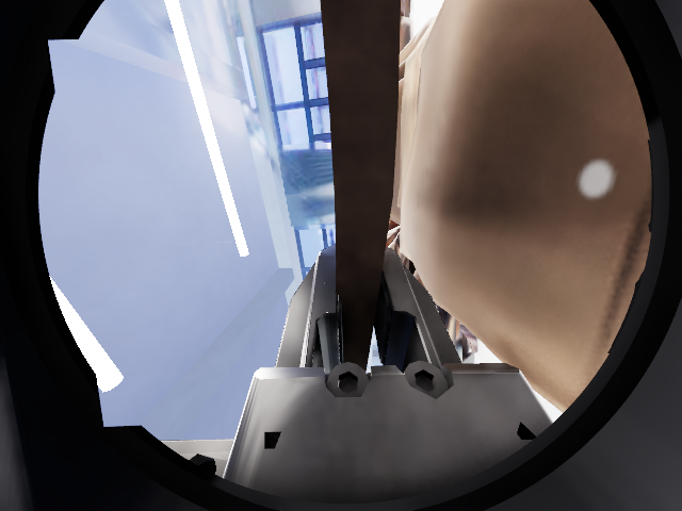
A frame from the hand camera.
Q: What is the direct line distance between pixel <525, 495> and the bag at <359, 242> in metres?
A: 0.048 meters
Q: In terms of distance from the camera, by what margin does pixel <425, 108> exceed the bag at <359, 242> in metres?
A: 0.249 meters
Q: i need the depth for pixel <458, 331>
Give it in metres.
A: 0.498 meters
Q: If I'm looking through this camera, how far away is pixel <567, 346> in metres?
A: 0.178 meters
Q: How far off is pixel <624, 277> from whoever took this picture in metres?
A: 0.140 meters
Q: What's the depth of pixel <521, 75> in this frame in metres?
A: 0.180 meters
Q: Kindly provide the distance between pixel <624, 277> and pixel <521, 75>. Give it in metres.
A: 0.165 meters
